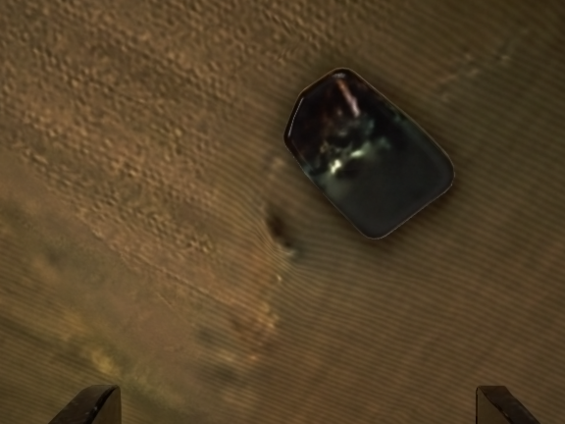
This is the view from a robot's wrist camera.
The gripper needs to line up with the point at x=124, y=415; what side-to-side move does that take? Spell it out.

Left by eleven centimetres

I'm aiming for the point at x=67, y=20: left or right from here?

Left

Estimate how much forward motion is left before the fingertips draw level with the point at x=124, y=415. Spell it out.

Seventeen centimetres

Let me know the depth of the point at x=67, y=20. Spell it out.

Twenty-four centimetres

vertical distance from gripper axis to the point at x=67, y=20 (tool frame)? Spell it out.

Up by thirteen centimetres

